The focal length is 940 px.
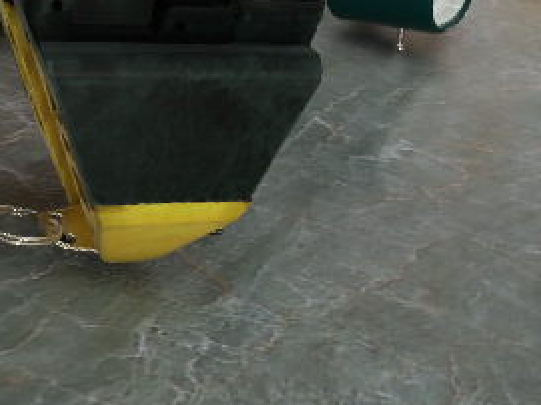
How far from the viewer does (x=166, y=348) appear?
207 millimetres

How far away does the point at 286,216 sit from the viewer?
0.280 meters

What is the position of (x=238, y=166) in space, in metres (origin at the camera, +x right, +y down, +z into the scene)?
(-0.007, -0.008, 0.203)

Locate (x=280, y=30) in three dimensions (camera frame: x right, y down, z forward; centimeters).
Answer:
(0.2, -3.6, 19.8)

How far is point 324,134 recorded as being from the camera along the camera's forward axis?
348mm

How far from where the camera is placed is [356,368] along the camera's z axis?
21.9 cm

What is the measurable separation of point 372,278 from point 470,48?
27.9cm

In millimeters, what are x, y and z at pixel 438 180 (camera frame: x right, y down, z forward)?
(56, -8, 333)

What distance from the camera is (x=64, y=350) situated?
0.646 feet

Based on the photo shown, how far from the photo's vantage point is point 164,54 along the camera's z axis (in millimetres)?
185

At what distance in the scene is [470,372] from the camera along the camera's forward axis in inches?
9.04

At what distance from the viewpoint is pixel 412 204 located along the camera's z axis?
31.0cm

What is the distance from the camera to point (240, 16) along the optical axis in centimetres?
19.1
